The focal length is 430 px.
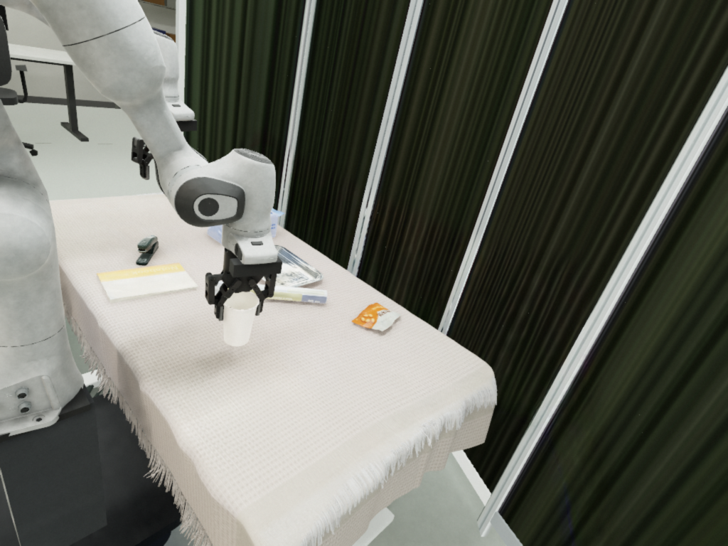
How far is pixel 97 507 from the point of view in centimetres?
88.0

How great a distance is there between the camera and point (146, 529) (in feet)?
3.654

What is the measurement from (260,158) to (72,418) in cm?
56.1

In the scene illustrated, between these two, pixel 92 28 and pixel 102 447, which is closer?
pixel 92 28

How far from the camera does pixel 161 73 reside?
0.590 metres

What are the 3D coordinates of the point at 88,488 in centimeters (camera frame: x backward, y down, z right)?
(-84.1, 42.6, -54.4)

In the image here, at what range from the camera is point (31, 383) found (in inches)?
26.39

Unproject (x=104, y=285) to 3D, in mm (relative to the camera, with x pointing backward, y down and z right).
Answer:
(-1059, 31, -644)

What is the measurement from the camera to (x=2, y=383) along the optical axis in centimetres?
64.8

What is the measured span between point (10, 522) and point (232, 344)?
78.6cm

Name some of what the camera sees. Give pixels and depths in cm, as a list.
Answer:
- black stapler [147, 243]: 118.6 cm

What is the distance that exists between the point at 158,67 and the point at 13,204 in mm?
254

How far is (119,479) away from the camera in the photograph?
1.214 m

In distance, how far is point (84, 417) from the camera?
29.98 inches

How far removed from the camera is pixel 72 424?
75.2 cm

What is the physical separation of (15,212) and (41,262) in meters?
0.070

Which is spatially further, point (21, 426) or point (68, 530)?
point (68, 530)

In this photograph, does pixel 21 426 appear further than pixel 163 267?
No
